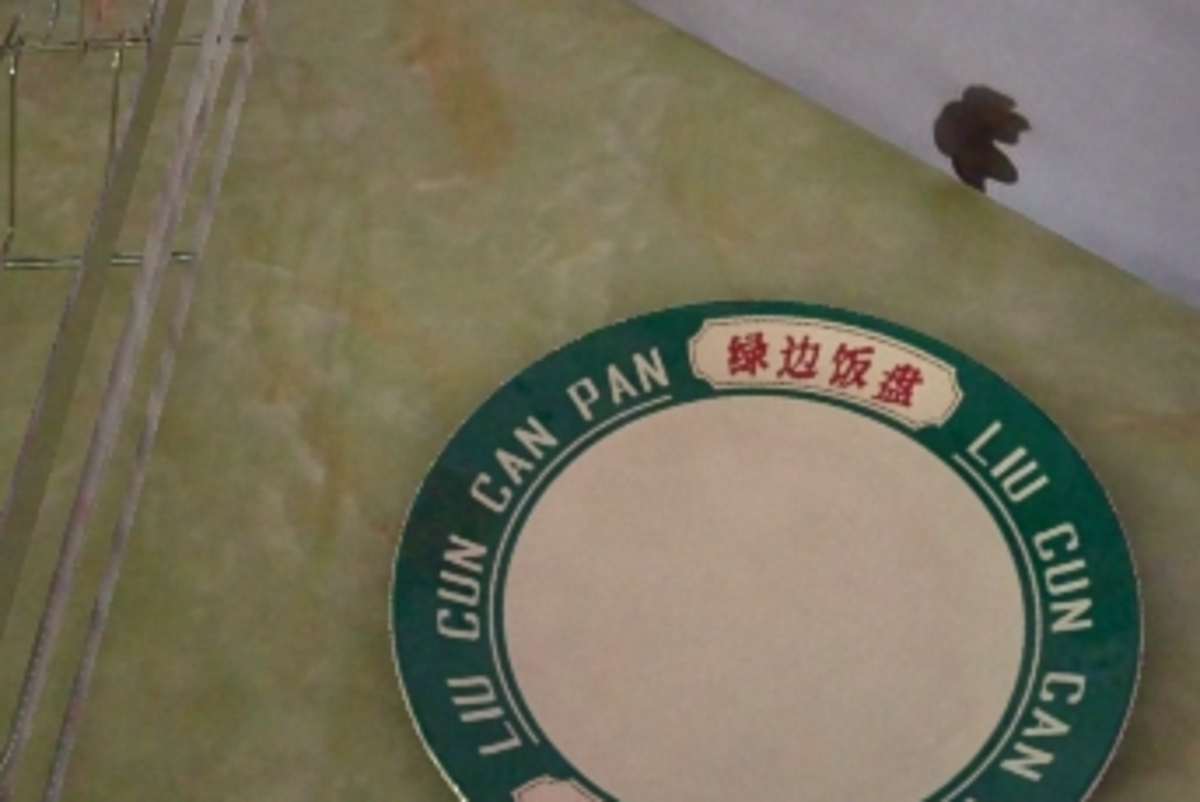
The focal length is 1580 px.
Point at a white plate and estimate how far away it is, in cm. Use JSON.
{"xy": [575, 628], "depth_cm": 39.8}
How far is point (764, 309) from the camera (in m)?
0.450
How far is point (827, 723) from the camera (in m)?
0.375
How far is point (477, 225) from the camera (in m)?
0.510
